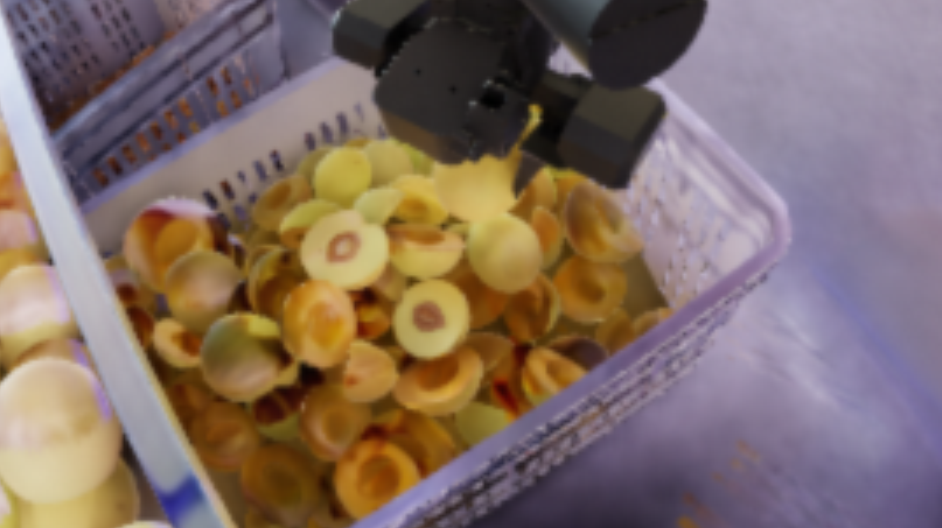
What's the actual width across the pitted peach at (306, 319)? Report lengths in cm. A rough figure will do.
6
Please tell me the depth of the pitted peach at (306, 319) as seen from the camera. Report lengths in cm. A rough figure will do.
53
